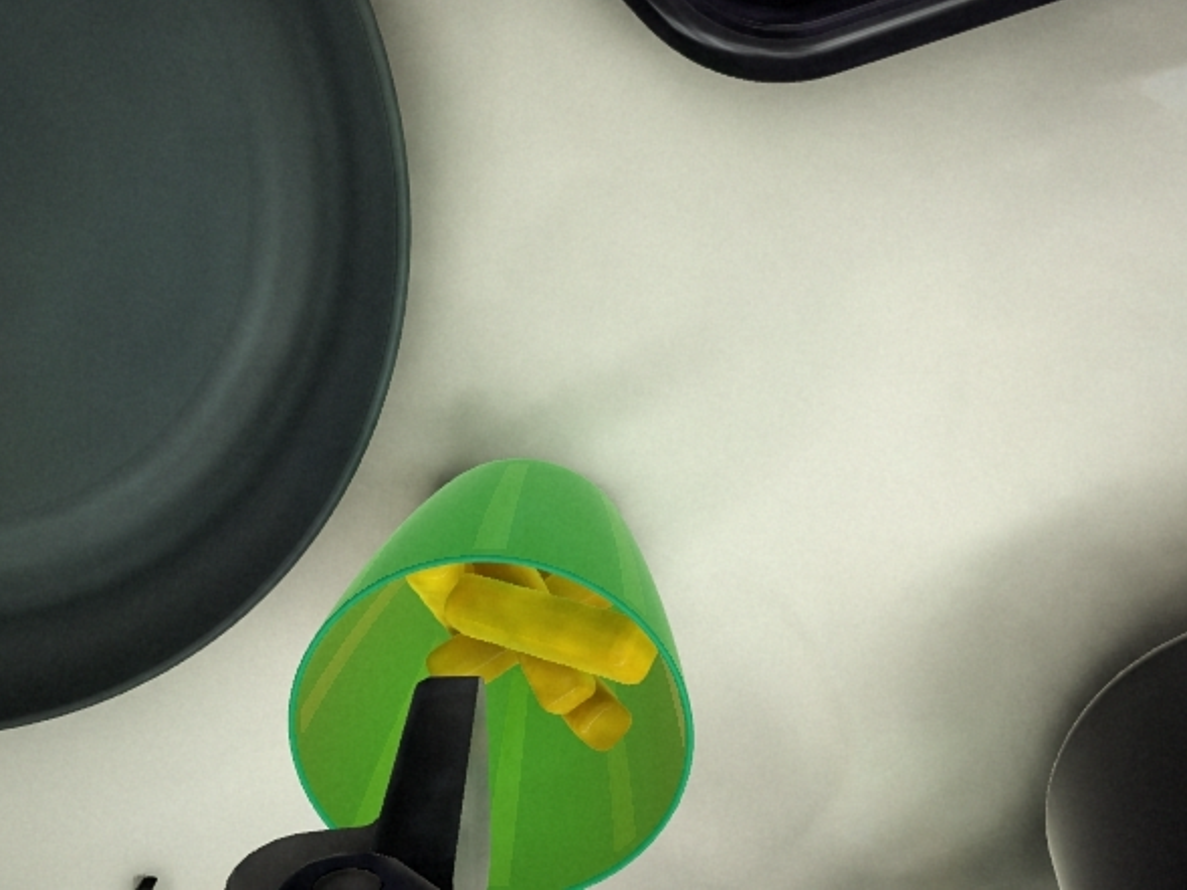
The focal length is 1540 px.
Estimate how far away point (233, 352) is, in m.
0.344
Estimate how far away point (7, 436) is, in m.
0.355
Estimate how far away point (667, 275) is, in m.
0.341
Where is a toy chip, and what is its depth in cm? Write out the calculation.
Position in the image: (531, 626)
Endpoints: (541, 657), (560, 597)
Apparent size = √((560 − 541)² + (657 − 597)²) = 63 px
Physical size ≈ 1.3 cm
Distance from the camera = focal length × physical size ÷ apparent size = 1540 × 1.3 ÷ 63 = 31.8 cm
